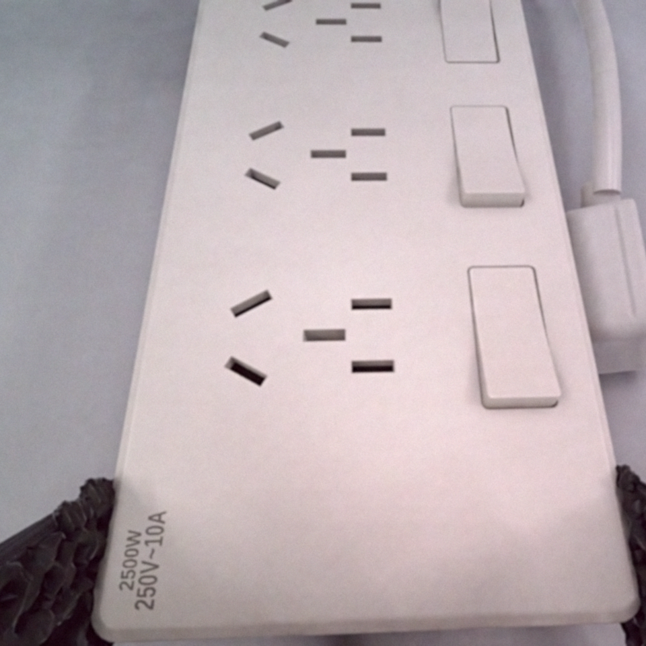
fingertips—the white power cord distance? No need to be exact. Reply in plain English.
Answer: About 11 cm straight-line.
